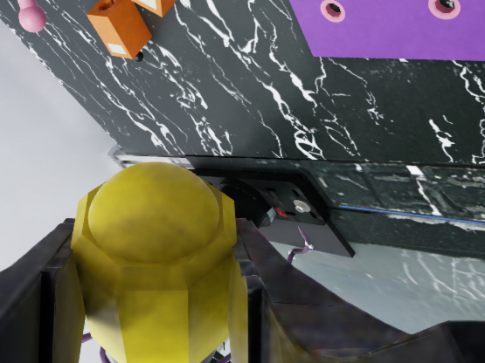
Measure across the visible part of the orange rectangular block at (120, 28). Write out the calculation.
Real size ≈ 4.2 cm
Opposite edges: (102, 40), (141, 16)
Size in pixels = √((141 − 102)² + (40 − 16)²) = 46 px
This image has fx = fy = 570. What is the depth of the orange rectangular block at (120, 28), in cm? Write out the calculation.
Depth = focal length × real size / size in pixels = 570 × 4.2 / 46 = 52.0 cm
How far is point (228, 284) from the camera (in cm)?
12.8
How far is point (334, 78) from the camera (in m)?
0.416
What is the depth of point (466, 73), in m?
0.340
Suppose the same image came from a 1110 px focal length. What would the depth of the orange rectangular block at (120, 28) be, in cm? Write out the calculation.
Depth = focal length × real size / size in pixels = 1110 × 4.2 / 46 = 101.3 cm
